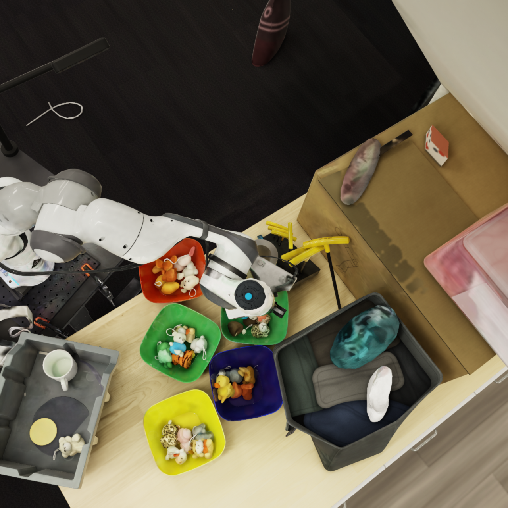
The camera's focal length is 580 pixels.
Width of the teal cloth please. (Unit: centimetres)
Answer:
roughly 11 centimeters
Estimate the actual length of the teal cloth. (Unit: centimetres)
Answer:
roughly 20 centimeters
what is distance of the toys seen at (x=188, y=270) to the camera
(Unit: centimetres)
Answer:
roughly 177 centimeters
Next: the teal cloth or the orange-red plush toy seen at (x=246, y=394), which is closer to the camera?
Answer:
the teal cloth
